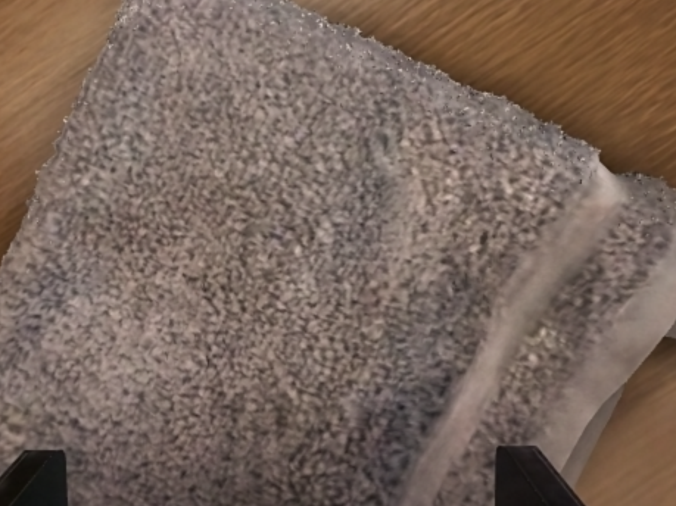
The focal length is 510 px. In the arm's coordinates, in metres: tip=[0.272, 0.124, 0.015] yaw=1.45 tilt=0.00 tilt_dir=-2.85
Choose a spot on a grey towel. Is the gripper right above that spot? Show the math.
Grey towel: at (402, 244)
Where the gripper would land: (283, 400)
Error right in the picture ~ 0.032 m
Error up in the picture ~ 0.043 m
Picture right, in the arm's axes = (cos(yaw), sin(yaw)) = (cos(1.45), sin(1.45)) = (0.121, 0.993)
Picture up, in the arm's axes = (-sin(yaw), cos(yaw)) = (-0.993, 0.121)
Move = error right * picture right + error up * picture up = 0.032 * (0.121, 0.993) + 0.043 * (-0.993, 0.121) = (-0.039, 0.037) m
Target = tip + move = (0.272, 0.124) + (-0.039, 0.037) = (0.233, 0.161) m
Distance to move = sqrt((-0.039)**2 + 0.037**2) = 0.054 m
Lined up (within 0.02 m)? 0.054 >= 0.02, so no
